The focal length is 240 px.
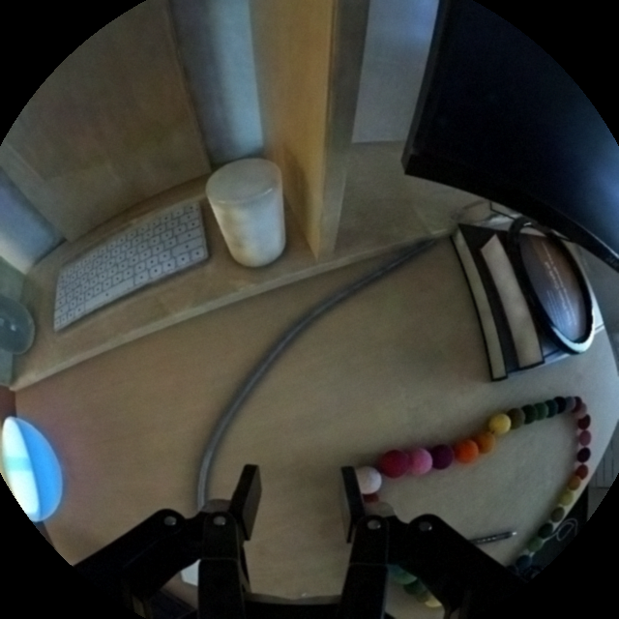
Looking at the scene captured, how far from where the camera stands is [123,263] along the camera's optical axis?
9.55 inches

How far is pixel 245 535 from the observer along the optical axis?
0.219 feet

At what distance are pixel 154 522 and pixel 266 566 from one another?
0.696 feet

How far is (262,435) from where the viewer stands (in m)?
0.203

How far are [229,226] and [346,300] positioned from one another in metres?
0.141

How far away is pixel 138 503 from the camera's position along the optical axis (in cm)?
16.0

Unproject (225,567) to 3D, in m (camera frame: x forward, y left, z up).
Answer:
(0.037, 0.024, -0.073)

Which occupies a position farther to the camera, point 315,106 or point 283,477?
point 283,477

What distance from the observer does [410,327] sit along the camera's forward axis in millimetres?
247

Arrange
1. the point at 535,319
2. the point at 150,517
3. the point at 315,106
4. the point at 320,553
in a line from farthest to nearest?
the point at 535,319
the point at 320,553
the point at 315,106
the point at 150,517

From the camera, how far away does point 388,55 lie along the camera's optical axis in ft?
0.654

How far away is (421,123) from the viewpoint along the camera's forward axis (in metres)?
0.086

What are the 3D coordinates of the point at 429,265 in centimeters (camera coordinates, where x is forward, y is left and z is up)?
(27.8, -15.4, 5.6)

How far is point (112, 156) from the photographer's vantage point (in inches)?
8.10

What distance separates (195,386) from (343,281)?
0.194 metres

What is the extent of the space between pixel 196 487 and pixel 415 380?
0.825ft
